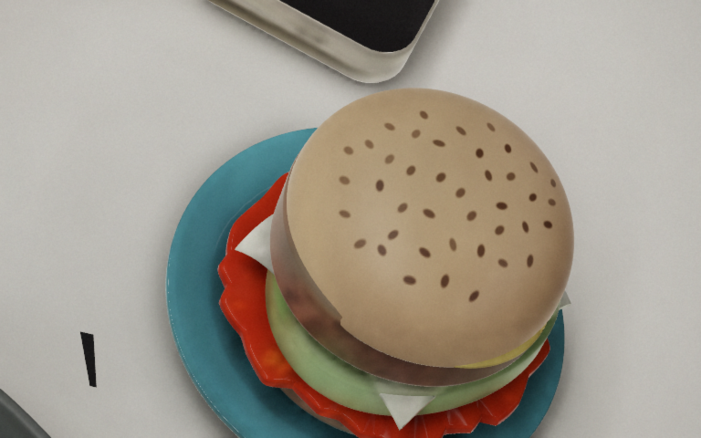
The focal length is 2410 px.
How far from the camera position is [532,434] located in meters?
0.578

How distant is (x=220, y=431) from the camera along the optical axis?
556 mm

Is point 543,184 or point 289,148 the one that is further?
point 289,148

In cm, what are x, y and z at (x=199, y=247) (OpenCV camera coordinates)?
(-3.6, 0.7, 56.6)

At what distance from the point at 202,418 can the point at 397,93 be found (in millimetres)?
88

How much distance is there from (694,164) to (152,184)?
5.76 inches

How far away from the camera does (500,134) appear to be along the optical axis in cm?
53.5

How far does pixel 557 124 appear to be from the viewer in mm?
625

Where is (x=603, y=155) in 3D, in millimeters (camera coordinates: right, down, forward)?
(66, -16, 624)

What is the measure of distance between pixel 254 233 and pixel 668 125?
138 mm

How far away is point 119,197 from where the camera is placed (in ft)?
1.898

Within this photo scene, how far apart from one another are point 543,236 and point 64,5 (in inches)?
5.84

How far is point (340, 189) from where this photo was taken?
1.706 ft

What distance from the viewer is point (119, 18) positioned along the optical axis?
0.603 metres

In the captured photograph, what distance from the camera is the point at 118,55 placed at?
598 mm

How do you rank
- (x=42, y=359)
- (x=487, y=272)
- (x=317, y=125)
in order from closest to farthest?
1. (x=487, y=272)
2. (x=42, y=359)
3. (x=317, y=125)

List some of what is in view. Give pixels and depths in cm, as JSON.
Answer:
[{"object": "toy hamburger", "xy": [397, 332], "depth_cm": 51.5}]

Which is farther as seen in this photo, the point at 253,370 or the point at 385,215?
the point at 253,370
